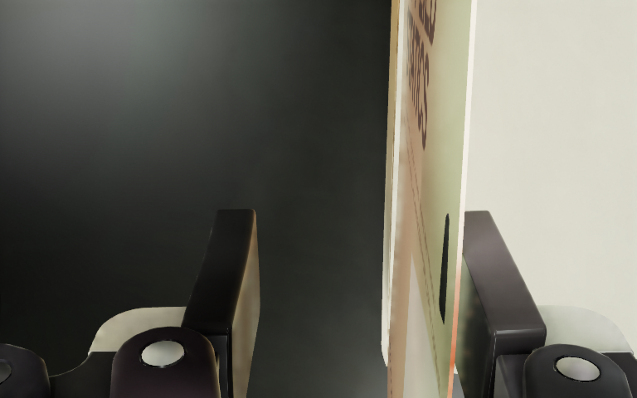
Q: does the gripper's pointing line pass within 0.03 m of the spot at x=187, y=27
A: no
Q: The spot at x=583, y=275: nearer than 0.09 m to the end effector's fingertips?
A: no
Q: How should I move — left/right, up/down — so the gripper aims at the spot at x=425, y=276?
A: 0.019 m to the right; 0.022 m down
